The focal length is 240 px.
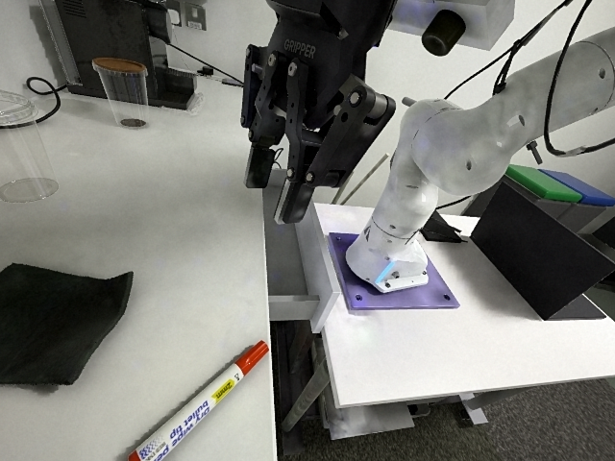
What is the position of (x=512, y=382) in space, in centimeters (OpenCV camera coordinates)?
(42.9, 32.0, 52.3)

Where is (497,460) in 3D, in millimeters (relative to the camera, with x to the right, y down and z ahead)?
(784, 956, 1033)

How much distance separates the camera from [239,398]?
9.43 inches

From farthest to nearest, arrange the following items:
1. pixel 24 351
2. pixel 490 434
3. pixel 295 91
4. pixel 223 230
pixel 490 434 → pixel 223 230 → pixel 24 351 → pixel 295 91

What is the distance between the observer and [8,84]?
1.765 ft

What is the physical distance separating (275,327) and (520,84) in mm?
1224

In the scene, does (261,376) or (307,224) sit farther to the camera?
(307,224)

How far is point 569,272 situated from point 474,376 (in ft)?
1.18

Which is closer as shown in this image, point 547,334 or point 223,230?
point 223,230

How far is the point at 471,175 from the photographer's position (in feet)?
1.13

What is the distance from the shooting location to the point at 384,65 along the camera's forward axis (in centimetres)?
128.5

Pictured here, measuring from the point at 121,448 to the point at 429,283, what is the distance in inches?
26.51

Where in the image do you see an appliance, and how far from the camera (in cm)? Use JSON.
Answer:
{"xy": [49, 5], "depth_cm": 56.5}

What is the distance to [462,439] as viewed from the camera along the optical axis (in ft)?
3.48

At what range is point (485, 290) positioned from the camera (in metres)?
0.72

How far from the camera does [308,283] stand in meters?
0.58

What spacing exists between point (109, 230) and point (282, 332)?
3.160 feet

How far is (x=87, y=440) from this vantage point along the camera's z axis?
0.19m
